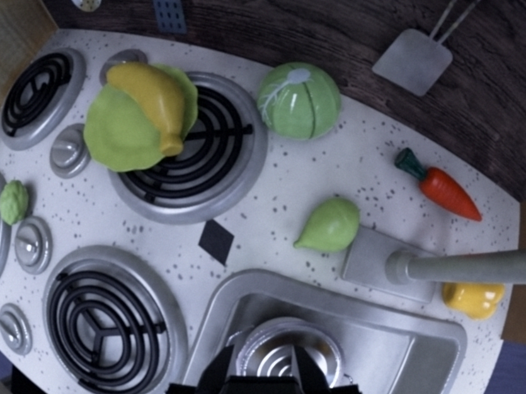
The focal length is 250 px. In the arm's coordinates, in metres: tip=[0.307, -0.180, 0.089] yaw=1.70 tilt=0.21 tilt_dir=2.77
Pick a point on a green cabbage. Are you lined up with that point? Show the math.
Green cabbage: pixel (302, 107)
Spot straight below the gripper: (259, 340)
Error right in the image ≈ 0.025 m
Error up in the image ≈ 0.167 m
Image right, in the arm's axes = (cos(yaw), sin(yaw)) = (cos(1.70), sin(1.70)) = (-0.129, 0.992)
Image up, in the arm's axes = (-sin(yaw), cos(yaw)) = (-0.992, -0.129)
Move = error right · image right + error up · image up = 0.025 · (-0.129, 0.992) + 0.167 · (-0.992, -0.129) = (-0.169, 0.003) m
Target = tip + move = (0.307, -0.180) + (-0.169, 0.003) = (0.138, -0.177) m
Length of the move = √((-0.169)² + 0.003²) = 0.169 m
Lined up (within 0.02 m)? 0.169 ≥ 0.02, so no
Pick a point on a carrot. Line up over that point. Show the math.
Carrot: pixel (430, 183)
Spot straight below the gripper: (259, 340)
Error right in the image ≈ 0.143 m
Error up in the image ≈ 0.126 m
Image right, in the arm's axes = (cos(yaw), sin(yaw)) = (cos(1.70), sin(1.70)) = (-0.129, 0.992)
Image up, in the arm's axes = (-sin(yaw), cos(yaw)) = (-0.992, -0.129)
Move = error right · image right + error up · image up = 0.143 · (-0.129, 0.992) + 0.126 · (-0.992, -0.129) = (-0.143, 0.126) m
Target = tip + move = (0.307, -0.180) + (-0.143, 0.126) = (0.164, -0.054) m
Length of the move = √((-0.143)² + 0.126²) = 0.191 m
Already lined up (within 0.02 m)? 0.191 ≥ 0.02, so no
